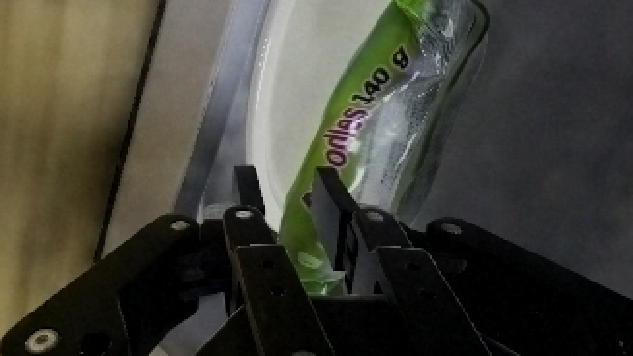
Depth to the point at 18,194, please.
14.5 centimeters
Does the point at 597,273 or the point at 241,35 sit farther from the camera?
the point at 597,273
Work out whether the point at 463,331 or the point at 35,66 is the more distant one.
the point at 35,66
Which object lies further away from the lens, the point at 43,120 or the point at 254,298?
the point at 43,120
